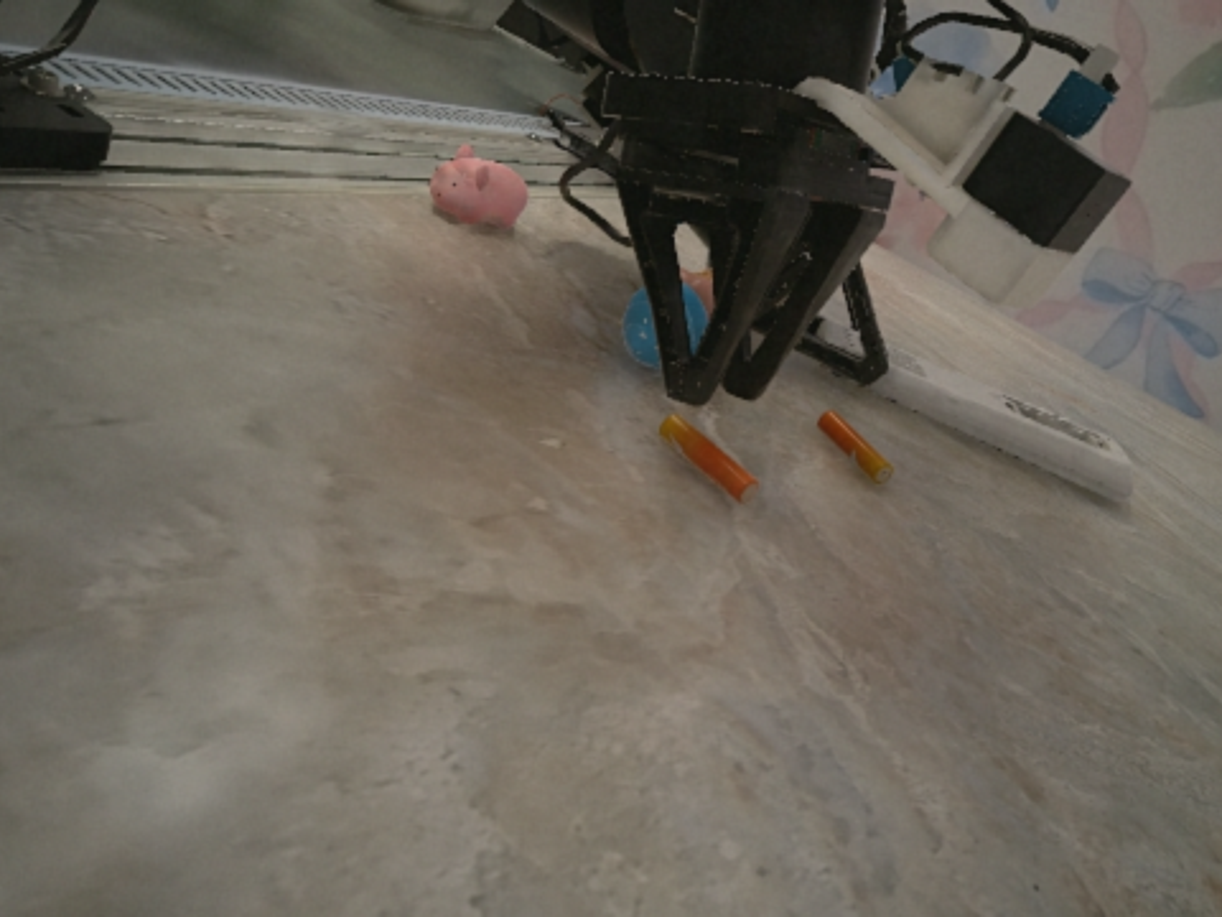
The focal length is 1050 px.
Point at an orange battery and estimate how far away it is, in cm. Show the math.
Position in the image: (729, 480)
Opposite edges: (664, 422), (753, 496)
Apparent span = sqrt((753 - 664)^2 + (496 - 422)^2) = 116 px
Actual span ≈ 4.3 cm
Depth = focal length * actual span / apparent span = 1050 * 4.3 / 116 = 38.9 cm
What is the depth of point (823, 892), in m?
0.222
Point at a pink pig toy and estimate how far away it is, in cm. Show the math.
Position in the image: (497, 197)
Opposite edges: (437, 168), (518, 213)
Apparent span = sqrt((518 - 437)^2 + (213 - 168)^2) = 93 px
Actual span ≈ 4.4 cm
Depth = focal length * actual span / apparent span = 1050 * 4.4 / 93 = 49.7 cm
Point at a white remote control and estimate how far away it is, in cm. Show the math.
Position in the image: (996, 424)
Opposite edges: (886, 374), (1132, 477)
Apparent span = sqrt((1132 - 886)^2 + (477 - 374)^2) = 267 px
Actual span ≈ 14.3 cm
Depth = focal length * actual span / apparent span = 1050 * 14.3 / 267 = 56.2 cm
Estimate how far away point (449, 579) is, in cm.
26.1
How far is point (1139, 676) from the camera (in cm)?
38.7
